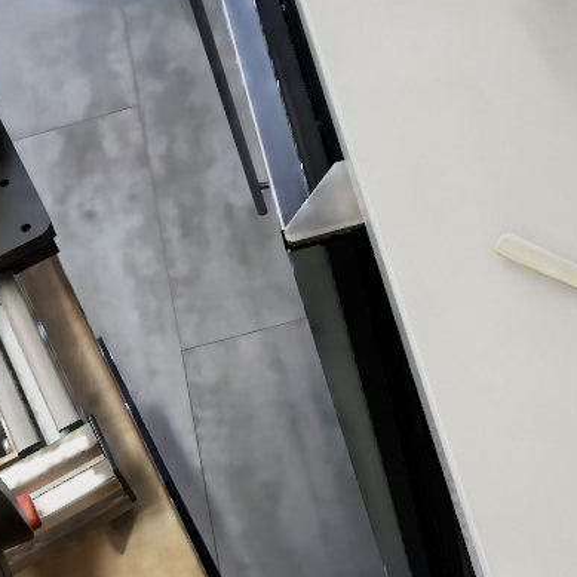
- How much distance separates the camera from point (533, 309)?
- 518 mm.
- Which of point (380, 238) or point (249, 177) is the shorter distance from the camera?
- Point (380, 238).
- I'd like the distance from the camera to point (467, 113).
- 583 mm.
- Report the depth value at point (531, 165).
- 559 mm.
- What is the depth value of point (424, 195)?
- 561 mm.
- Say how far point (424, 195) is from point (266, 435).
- 961 mm.
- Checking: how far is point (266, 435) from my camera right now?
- 1491 mm.
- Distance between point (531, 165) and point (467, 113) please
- 44 mm.
